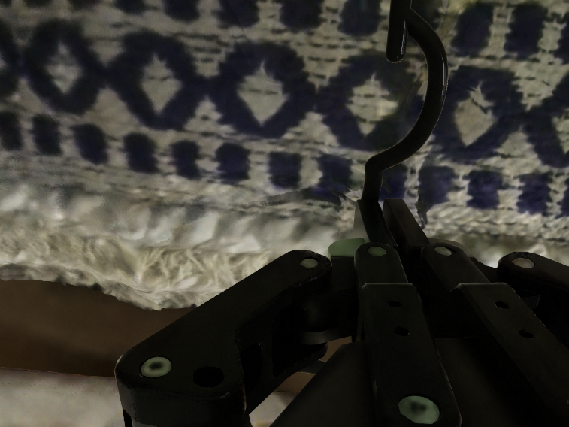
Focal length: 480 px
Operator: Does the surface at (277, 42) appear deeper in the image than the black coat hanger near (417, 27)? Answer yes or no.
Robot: yes
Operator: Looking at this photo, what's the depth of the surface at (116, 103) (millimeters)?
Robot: around 210 mm
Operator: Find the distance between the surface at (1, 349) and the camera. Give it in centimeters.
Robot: around 42.5 cm
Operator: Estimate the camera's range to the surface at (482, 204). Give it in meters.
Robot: around 0.211 m
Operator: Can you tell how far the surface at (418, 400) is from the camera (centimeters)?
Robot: around 7.3 cm
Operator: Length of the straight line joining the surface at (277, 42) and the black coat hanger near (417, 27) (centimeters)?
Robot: around 6.4 cm
